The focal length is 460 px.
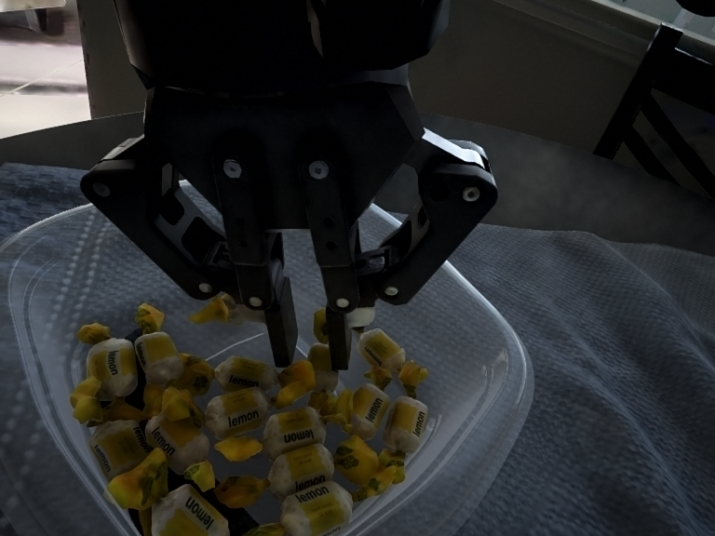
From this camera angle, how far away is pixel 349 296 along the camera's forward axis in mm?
167

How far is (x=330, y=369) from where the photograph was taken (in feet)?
0.652

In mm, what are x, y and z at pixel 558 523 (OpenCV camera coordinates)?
(83, 106, 189)

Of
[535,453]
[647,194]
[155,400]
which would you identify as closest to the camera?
[155,400]

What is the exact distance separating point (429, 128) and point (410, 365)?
341 millimetres

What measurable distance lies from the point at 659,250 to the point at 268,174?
387mm

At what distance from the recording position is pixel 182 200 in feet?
0.561

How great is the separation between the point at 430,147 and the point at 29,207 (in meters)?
0.219

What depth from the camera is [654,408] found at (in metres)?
0.255

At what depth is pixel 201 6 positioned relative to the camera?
89mm

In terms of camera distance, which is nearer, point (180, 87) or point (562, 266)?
point (180, 87)

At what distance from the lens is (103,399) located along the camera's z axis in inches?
6.68

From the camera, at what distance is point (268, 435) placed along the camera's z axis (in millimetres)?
170

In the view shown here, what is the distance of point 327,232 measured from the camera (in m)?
0.144

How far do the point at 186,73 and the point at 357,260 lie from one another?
0.309 ft

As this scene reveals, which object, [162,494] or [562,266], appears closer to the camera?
[162,494]

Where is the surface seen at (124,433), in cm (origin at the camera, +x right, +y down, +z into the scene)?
(-8.1, 5.7, 15.8)
